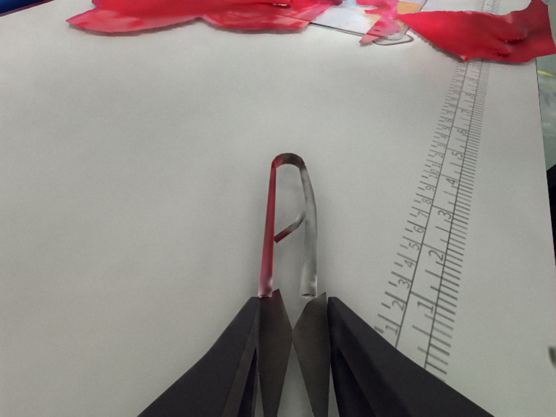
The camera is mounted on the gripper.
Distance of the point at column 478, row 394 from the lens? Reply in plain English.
81 millimeters or so.

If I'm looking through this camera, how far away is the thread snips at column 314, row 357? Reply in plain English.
Somewhere near 76 millimeters.

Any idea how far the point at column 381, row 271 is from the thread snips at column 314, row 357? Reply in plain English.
Best guess: 48 millimeters.

